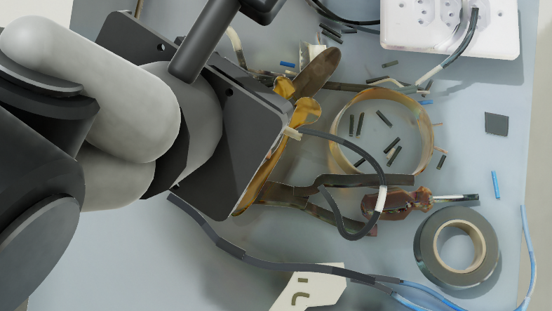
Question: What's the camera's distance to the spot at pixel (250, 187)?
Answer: Roughly 53 cm

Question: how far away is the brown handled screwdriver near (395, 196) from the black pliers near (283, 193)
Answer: Roughly 9 cm

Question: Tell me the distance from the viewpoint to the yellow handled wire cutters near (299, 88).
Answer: Roughly 56 cm

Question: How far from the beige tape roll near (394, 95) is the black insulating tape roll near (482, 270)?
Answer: Roughly 16 cm

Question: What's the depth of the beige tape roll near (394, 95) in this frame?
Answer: Roughly 58 cm

